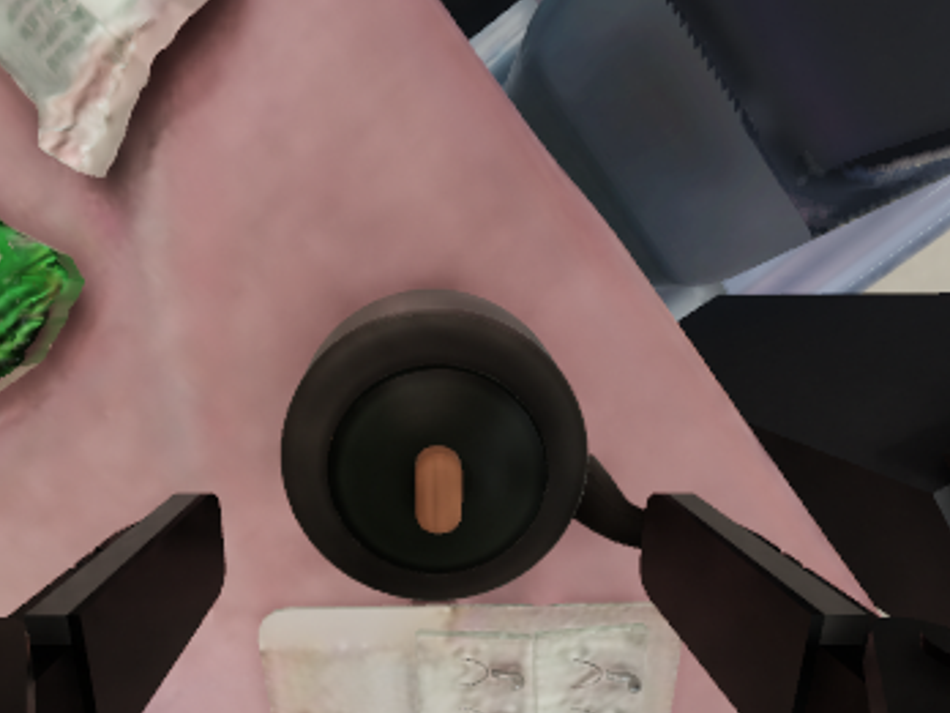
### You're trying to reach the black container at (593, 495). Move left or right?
right

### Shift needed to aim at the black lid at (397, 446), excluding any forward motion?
left 0.008m, then up 0.010m

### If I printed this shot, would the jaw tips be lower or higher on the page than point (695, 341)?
lower

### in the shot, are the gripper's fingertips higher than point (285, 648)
yes

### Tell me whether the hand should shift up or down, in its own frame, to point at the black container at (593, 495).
down

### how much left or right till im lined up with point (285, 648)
left 0.061m

